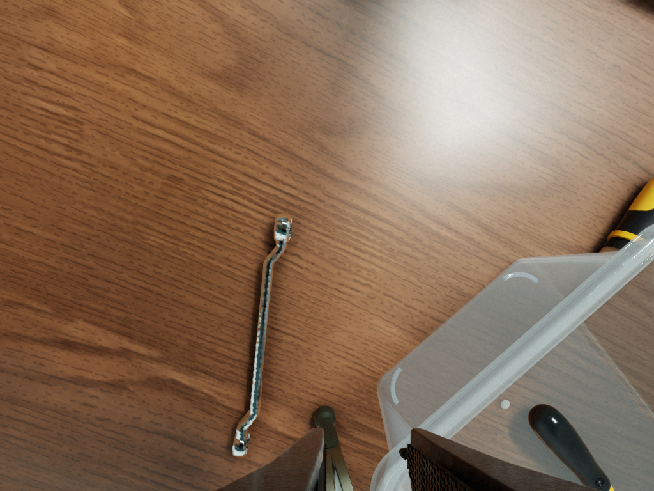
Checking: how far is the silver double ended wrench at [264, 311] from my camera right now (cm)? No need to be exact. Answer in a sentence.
From the look of it, the silver double ended wrench at [264, 311] is 23 cm from the camera.
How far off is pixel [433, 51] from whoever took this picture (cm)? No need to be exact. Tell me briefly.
Pixel [433, 51] lies at roughly 24 cm from the camera.
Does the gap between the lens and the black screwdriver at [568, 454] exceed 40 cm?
No.
